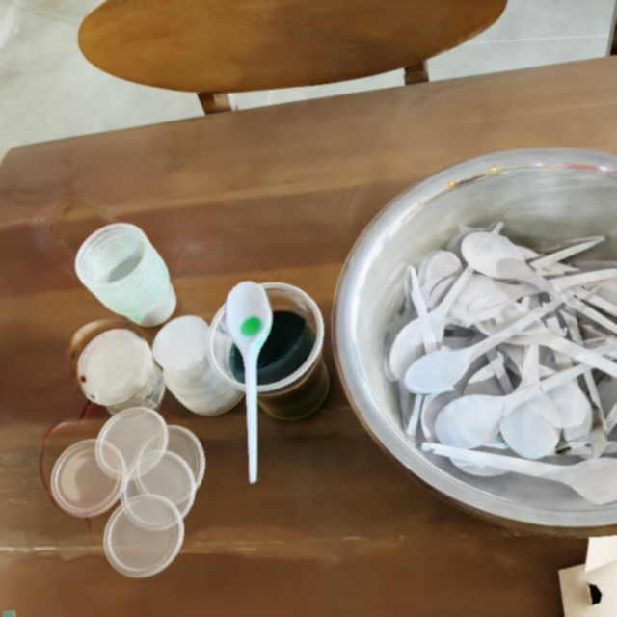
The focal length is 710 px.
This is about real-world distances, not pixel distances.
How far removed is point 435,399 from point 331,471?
11.0 centimetres

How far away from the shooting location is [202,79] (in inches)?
33.71

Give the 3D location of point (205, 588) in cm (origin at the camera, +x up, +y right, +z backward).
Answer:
(-22.5, -8.3, -56.9)

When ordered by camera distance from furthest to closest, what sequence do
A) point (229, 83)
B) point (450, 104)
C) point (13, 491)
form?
point (229, 83), point (450, 104), point (13, 491)

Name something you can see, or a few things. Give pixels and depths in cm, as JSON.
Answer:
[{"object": "clear plastic lid", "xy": [150, 545], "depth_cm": 58.9}, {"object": "white plastic spoon", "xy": [583, 355], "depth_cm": 54.1}]

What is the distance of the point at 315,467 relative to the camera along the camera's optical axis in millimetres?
599

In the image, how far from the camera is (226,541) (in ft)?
1.917

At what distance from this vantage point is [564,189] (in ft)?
1.879

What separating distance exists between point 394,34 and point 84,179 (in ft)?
1.287

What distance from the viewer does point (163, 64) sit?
0.839 metres

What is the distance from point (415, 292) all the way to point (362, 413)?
0.466 ft

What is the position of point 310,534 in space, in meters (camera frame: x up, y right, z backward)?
(-0.183, 0.002, -0.573)

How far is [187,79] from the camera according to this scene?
85.7cm

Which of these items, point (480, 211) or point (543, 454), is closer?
point (543, 454)

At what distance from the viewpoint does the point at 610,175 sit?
54.7cm

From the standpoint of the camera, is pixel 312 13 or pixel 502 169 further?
pixel 312 13

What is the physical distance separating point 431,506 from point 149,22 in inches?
23.68

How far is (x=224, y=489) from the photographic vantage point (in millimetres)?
606
